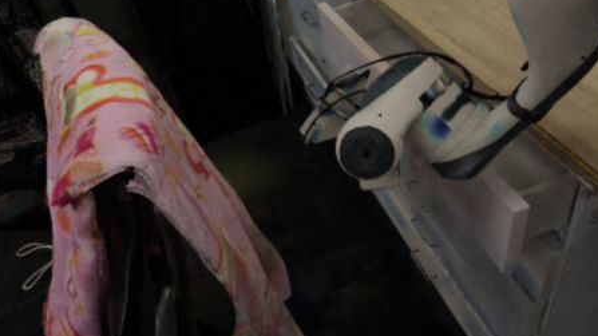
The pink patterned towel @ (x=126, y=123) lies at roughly 0.51 meters from the camera.
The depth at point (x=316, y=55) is 1.75 meters.
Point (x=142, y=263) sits 0.53 meters from the camera.
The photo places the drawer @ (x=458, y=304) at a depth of 1.17 meters.
